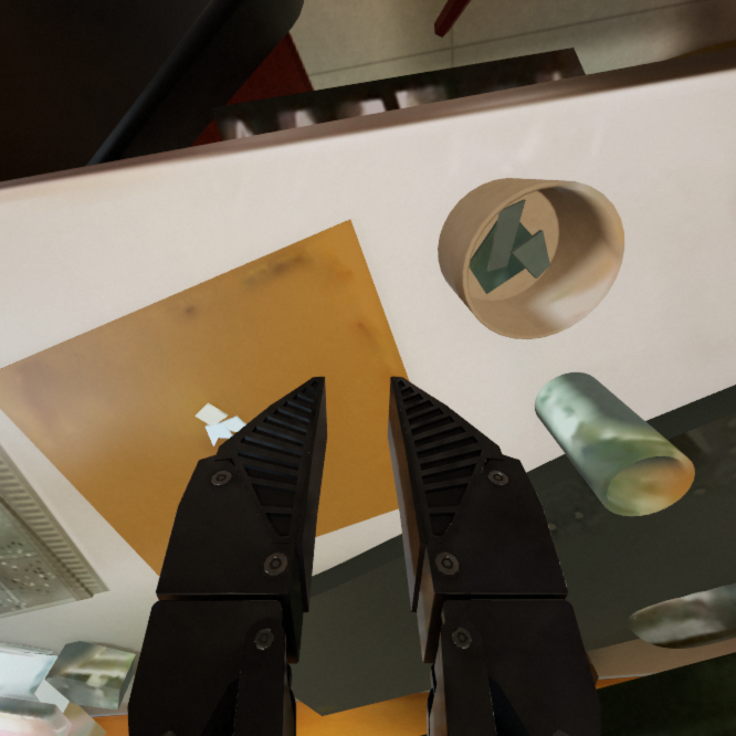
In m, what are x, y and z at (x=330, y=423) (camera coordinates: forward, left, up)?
(0.221, 0.023, -0.033)

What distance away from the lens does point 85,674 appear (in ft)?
1.04

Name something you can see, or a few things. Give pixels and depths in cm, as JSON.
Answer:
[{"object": "pink rectangular block", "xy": [21, 714], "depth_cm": 31.4}, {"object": "brown cup", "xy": [598, 251], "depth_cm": 14.6}, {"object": "shiny gray block", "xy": [102, 683], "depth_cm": 31.8}, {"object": "green cylindrical container", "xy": [571, 417], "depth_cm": 18.9}]

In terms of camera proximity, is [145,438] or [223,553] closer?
[223,553]

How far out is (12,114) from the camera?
1.531ft

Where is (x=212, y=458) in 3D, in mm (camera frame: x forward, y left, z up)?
(95, 41, -23)

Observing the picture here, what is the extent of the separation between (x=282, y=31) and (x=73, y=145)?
381 mm

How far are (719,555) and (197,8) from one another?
2.445 feet

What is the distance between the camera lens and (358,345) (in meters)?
0.20

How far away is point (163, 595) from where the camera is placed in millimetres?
65

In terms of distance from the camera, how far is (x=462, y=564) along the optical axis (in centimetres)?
7.2

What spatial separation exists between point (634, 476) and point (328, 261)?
0.18m

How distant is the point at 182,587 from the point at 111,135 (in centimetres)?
64.5

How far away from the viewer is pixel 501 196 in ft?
0.43

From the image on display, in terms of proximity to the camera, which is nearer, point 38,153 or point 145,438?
point 145,438

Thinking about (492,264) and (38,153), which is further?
(38,153)

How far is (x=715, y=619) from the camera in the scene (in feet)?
0.92

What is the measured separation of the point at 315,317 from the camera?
188mm
